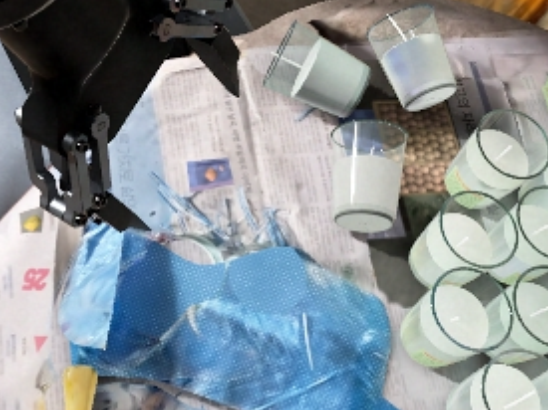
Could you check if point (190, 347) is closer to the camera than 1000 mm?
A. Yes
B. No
A
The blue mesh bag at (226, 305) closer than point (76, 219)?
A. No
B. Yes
A
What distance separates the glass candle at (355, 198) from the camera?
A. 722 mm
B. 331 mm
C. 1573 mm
A
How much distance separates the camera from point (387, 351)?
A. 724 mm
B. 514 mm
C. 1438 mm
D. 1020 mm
A
